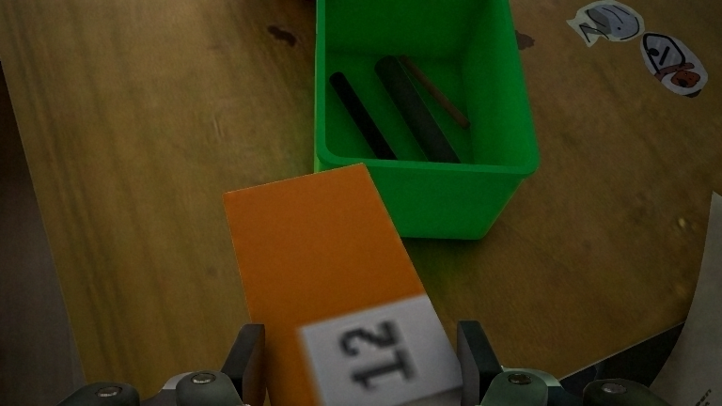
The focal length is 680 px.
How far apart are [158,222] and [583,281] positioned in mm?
230

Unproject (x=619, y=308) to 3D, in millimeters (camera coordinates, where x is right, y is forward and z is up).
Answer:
(139, 367, -57)

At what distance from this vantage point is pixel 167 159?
37.8cm

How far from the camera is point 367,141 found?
393 millimetres

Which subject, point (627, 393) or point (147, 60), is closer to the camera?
point (627, 393)

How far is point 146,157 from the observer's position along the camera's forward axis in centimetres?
37.7

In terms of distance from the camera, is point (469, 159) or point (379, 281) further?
point (469, 159)

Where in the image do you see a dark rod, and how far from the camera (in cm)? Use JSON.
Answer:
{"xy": [382, 150], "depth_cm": 38.5}

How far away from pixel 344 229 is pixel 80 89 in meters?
0.244

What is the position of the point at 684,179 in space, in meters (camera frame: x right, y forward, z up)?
(0.199, 0.420, 0.015)

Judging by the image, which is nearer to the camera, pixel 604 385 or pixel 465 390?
pixel 604 385

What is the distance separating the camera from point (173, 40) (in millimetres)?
424

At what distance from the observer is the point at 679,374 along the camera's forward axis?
0.362m

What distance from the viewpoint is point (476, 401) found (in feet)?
0.526

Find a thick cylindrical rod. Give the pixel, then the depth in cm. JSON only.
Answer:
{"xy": [404, 88], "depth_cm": 40.3}

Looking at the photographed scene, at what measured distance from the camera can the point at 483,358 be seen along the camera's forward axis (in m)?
0.163

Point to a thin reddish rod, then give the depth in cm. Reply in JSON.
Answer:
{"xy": [464, 126], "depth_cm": 40.8}

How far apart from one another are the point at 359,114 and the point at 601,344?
0.182m

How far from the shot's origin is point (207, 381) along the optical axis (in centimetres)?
14.6

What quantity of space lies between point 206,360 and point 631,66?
0.338m
